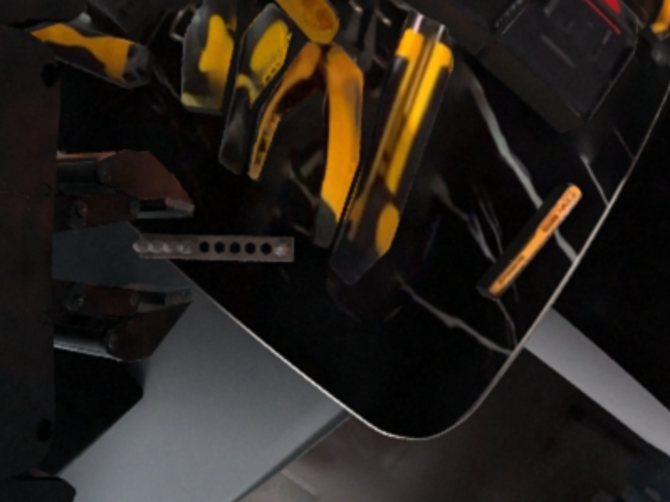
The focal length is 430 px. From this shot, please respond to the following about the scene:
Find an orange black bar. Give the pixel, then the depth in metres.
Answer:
[548, 210], 0.208 metres

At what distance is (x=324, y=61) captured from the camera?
20.2 centimetres

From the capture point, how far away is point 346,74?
0.203 metres

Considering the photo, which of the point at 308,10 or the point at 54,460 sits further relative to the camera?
the point at 54,460

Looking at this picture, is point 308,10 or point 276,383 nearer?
point 308,10

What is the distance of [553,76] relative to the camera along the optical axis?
0.189 m

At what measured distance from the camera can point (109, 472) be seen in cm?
53.0

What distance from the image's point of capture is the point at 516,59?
194 millimetres

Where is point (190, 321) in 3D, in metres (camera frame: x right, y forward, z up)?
(-0.186, 0.529, -0.090)

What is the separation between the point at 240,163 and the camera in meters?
0.211

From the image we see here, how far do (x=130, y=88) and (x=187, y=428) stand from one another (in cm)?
47.0

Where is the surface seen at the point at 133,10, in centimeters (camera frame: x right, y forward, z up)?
(-11.6, 20.2, 13.7)

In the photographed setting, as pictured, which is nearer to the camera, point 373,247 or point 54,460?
point 373,247

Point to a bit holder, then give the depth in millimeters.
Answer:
(158,245), 196 millimeters

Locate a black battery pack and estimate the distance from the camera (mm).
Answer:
(570, 64), 189 mm

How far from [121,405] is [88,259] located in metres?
0.202

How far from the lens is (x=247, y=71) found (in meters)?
0.197

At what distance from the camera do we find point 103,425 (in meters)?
0.406

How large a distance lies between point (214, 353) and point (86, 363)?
6.57 inches

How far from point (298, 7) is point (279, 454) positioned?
527mm
